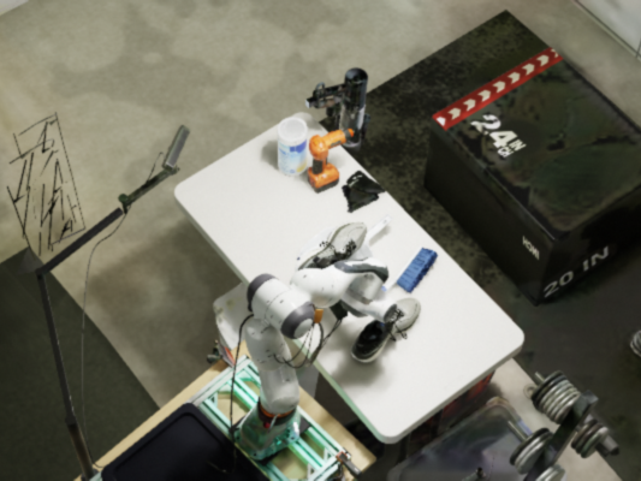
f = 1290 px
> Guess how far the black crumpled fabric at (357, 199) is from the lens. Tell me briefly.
Roughly 4.55m.
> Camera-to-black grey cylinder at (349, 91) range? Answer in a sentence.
The black grey cylinder at (349, 91) sits about 4.49m away.
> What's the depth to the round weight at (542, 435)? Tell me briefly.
4.06m, roughly.
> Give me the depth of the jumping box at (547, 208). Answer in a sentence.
I'd say 4.99m.
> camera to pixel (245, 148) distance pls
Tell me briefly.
Roughly 4.67m from the viewpoint.
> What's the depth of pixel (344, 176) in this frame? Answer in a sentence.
The camera is 4.61m from pixel (344, 176).
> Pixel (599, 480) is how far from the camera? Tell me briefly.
Estimated at 4.93m.
